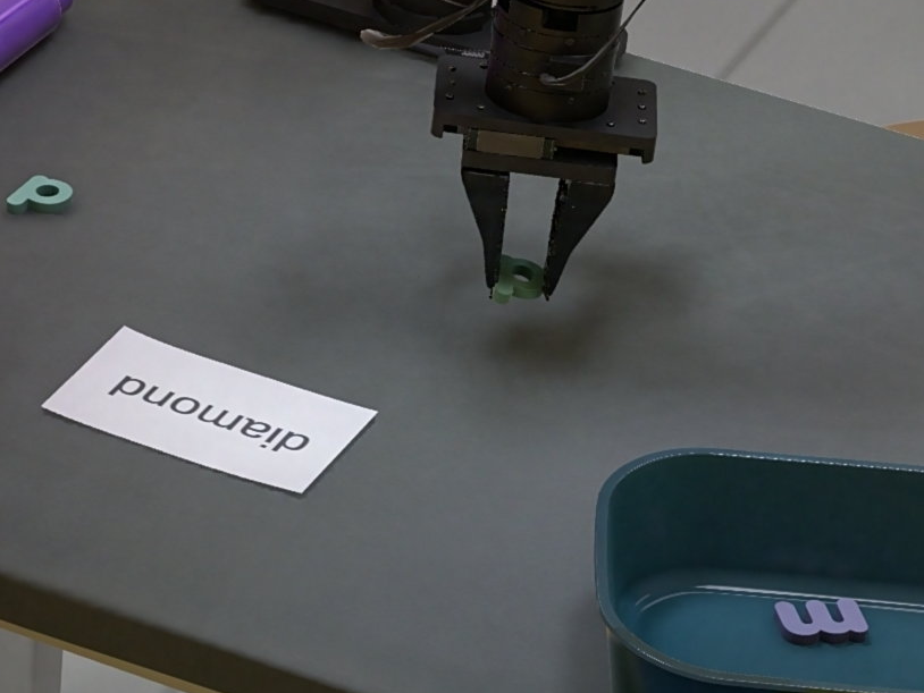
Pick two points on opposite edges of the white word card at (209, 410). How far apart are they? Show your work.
Physical span: about 13.0 cm
Edge pixels: (80, 367), (337, 454)
Span in the image = sqrt((337 - 80)^2 + (454 - 367)^2) = 271 px
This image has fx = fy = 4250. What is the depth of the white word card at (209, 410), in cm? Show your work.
Depth = focal length * physical span / span in the image = 4250 * 13.0 / 271 = 203.9 cm
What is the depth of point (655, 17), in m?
3.945
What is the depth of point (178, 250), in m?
2.044
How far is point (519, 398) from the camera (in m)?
1.963
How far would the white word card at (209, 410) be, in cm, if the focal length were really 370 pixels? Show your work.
Depth = focal length * physical span / span in the image = 370 * 13.0 / 271 = 17.7 cm
